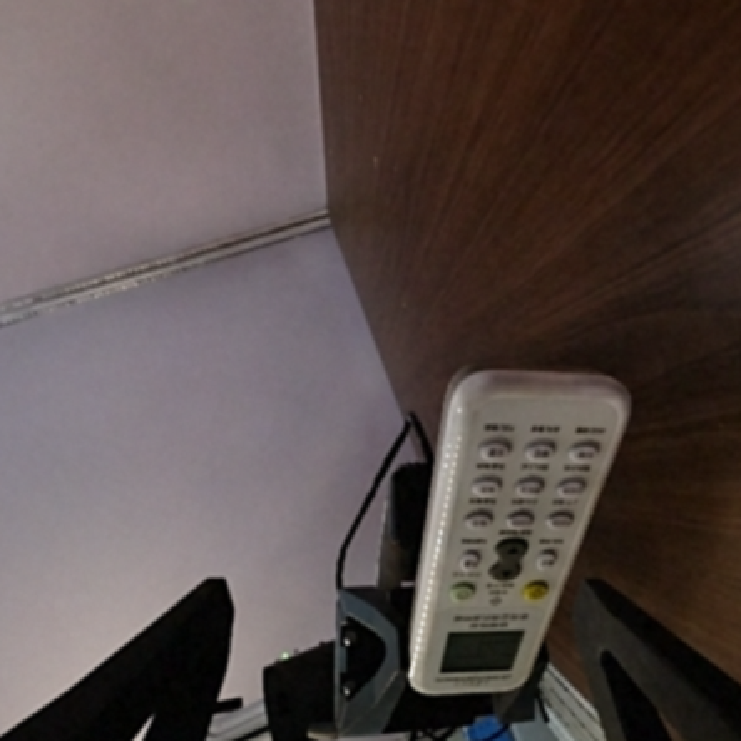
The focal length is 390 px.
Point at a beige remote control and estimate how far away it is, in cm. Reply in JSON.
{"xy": [502, 574], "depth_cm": 12.3}
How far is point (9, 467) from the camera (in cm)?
71.8
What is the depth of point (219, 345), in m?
0.773
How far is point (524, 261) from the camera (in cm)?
20.6
